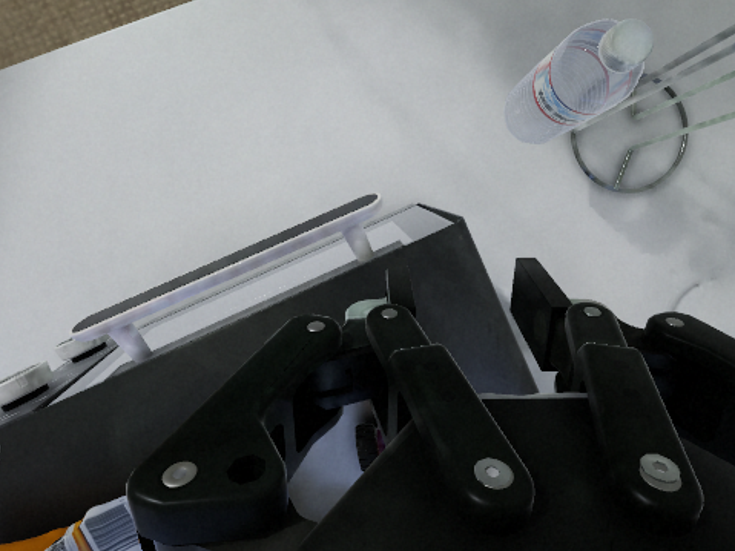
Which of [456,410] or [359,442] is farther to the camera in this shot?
[359,442]

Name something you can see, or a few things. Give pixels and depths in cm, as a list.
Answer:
- clear water bottle [562,94]: 35.1 cm

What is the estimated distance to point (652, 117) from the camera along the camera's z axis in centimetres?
49.1

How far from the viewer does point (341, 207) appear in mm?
306

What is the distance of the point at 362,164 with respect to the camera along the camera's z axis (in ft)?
1.628

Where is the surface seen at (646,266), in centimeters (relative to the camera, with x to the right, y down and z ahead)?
(29.9, -1.0, 50.5)

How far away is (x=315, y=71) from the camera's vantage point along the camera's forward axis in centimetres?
48.8

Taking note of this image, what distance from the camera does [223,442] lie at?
8.4 centimetres

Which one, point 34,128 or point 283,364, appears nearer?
point 283,364

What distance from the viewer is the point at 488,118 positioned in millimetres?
492

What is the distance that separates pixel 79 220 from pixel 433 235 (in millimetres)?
388

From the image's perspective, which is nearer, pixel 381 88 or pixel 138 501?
pixel 138 501

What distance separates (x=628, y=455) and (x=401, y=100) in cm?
46.4

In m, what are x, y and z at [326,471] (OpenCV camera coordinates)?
(-0.025, 0.120, 0.304)

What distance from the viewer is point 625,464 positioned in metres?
0.073

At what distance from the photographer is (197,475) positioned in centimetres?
7.8

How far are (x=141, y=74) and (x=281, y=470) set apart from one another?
0.514 m

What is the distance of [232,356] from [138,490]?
233 millimetres
